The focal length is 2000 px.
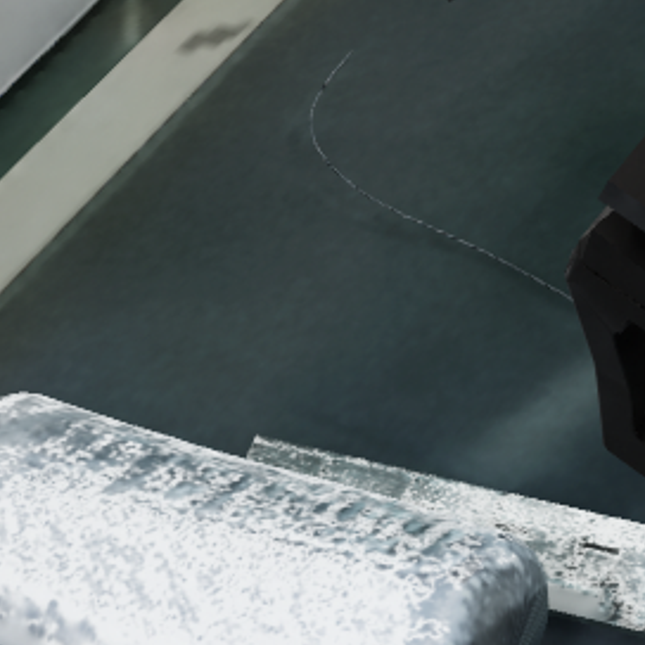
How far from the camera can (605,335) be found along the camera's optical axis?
0.410m

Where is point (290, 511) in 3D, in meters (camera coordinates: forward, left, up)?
(0.511, 0.008, -0.048)

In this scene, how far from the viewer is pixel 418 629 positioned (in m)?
0.475

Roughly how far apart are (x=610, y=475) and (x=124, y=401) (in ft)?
0.497

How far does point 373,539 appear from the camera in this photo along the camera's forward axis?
19.63 inches

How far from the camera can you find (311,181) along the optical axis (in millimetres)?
666

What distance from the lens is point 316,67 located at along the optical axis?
27.94 inches

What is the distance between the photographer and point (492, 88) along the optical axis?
0.684 meters

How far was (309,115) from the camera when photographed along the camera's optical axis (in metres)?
0.691

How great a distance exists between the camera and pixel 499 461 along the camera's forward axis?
563mm

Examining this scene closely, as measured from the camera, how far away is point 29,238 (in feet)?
2.192

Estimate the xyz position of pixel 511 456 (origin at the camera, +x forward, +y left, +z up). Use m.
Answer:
(0.564, -0.053, -0.038)

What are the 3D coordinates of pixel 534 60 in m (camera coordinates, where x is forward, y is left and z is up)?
(0.691, -0.073, 0.091)
